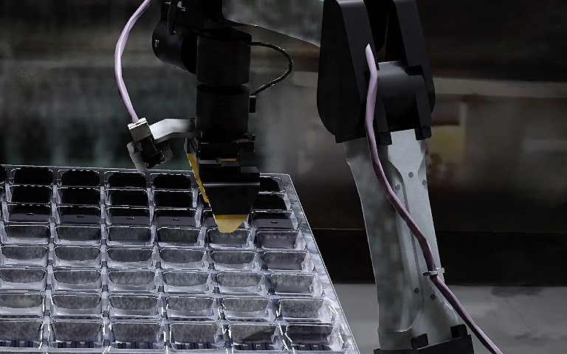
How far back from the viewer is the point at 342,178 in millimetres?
1924

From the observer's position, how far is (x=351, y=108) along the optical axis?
123.9cm

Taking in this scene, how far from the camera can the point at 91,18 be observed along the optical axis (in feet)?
5.861

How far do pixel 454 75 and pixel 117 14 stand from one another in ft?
1.520

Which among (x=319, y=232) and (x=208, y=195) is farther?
(x=319, y=232)

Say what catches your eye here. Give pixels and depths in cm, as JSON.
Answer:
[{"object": "black block", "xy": [139, 181], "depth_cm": 179.7}, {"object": "dark square block", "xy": [164, 217], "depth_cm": 168.8}]

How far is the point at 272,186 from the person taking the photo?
5.971 feet

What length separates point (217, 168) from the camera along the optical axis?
4.716 feet

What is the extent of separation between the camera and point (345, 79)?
4.065ft

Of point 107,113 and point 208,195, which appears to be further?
point 107,113

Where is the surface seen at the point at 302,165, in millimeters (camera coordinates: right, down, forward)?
(26, -16, 1908)

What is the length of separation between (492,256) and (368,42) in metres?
0.719

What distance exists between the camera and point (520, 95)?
191.7cm

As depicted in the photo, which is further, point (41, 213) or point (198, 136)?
point (41, 213)

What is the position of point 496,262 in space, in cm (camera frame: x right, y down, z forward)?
(28.6, 11.6, 187.0)

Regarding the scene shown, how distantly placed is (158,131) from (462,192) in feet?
2.044

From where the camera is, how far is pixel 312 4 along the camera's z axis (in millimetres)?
1297

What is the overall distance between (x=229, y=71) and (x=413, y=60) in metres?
0.246
